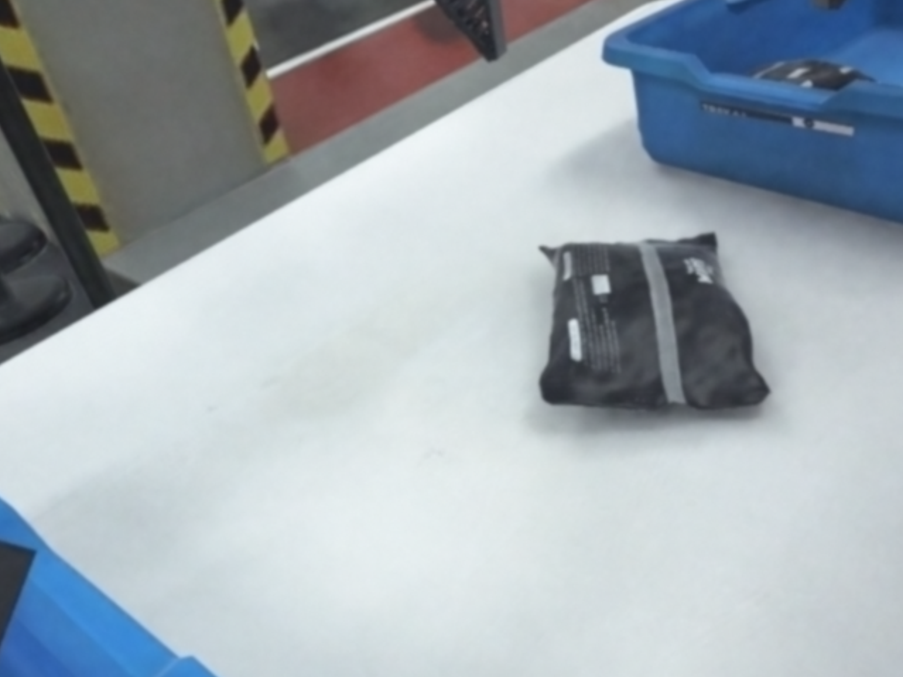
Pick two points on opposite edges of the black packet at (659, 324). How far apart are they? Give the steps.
True span ≈ 8.2 cm
Opposite edges: (551, 332), (747, 318)
Span in the image = sqrt((747 - 551)^2 + (332 - 318)^2) = 196 px
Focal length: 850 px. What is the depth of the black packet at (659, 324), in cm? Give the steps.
Depth = focal length * true span / span in the image = 850 * 8.2 / 196 = 35.6 cm
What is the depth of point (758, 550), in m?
0.282
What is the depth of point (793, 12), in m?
0.588
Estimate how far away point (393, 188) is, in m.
0.576
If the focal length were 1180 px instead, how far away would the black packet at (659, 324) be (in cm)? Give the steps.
Depth = focal length * true span / span in the image = 1180 * 8.2 / 196 = 49.4 cm
